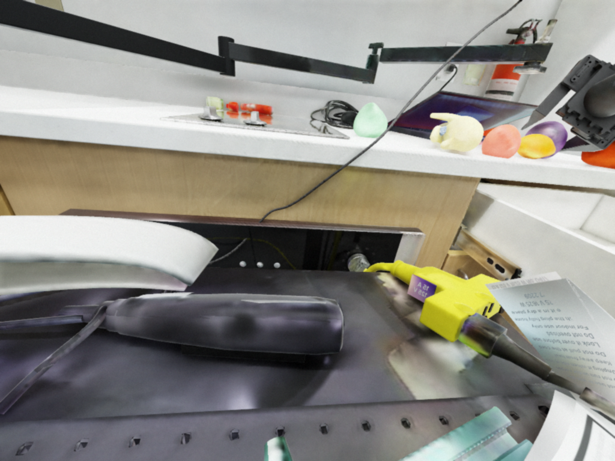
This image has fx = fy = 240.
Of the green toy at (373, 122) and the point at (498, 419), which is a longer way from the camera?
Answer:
green toy at (373, 122)
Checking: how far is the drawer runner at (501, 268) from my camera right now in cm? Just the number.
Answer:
39.8
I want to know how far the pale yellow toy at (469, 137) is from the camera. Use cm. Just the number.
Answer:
37.2
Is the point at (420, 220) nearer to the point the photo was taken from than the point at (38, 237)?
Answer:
Nope.
